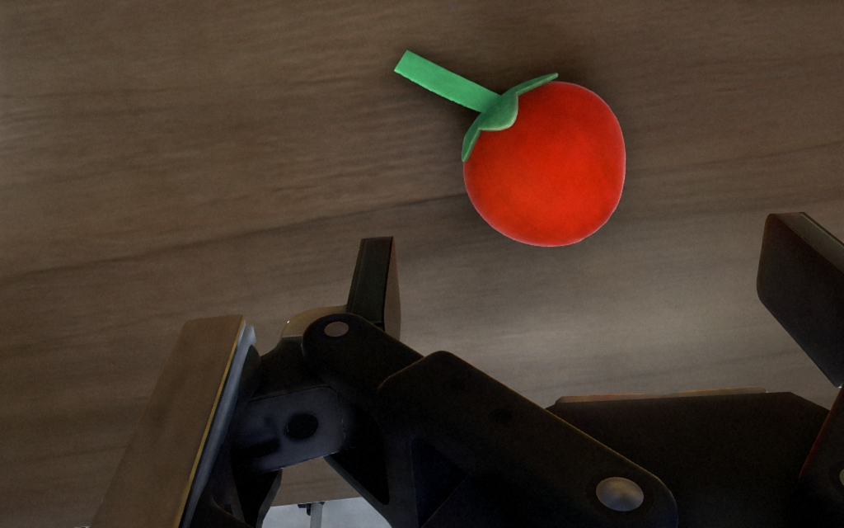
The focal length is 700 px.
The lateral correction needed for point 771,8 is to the right.
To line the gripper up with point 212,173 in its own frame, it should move 11.3 cm left and 1.3 cm down.
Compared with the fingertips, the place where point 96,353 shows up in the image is lower.
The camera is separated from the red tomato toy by 20.5 cm.
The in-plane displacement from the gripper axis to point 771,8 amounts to 7.8 cm right and 4.4 cm up.
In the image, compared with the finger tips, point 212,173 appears higher.
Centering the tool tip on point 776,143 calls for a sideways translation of 9.2 cm right.
